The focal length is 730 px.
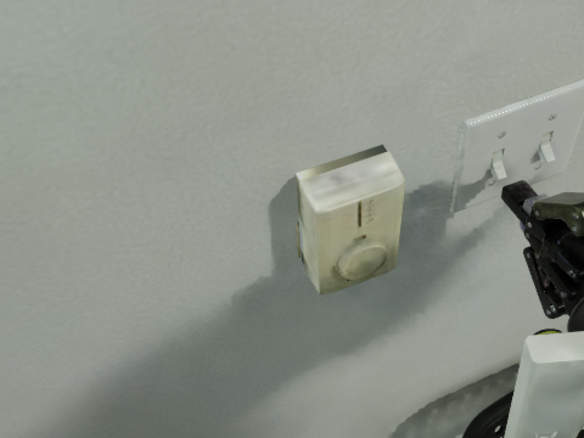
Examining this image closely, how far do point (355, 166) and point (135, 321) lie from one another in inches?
8.82

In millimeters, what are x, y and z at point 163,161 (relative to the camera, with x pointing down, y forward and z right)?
(-38, 474, -84)

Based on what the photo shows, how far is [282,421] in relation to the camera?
0.87 m

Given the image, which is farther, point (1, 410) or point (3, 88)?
point (1, 410)

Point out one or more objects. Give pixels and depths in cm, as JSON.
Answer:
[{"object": "thermostat knob", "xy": [366, 251], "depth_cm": 55.5}, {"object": "beige thermostat", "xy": [332, 190], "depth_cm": 52.0}, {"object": "light switch plate", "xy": [507, 128], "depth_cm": 58.2}]

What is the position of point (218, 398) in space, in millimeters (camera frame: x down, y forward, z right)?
(187, 757, -77)

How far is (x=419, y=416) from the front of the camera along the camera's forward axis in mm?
1033

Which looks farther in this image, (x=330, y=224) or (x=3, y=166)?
(x=330, y=224)

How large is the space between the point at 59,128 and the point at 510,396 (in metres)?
0.73

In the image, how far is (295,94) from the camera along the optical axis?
1.556ft

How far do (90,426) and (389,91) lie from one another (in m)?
0.44

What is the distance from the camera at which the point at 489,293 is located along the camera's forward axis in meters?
0.81

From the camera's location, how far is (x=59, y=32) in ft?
1.24

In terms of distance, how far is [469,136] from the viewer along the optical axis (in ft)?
1.87

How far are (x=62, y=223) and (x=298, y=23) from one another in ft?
0.67

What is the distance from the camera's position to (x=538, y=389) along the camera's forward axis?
1.465ft

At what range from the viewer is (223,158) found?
493 mm

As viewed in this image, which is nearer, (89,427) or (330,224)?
(330,224)
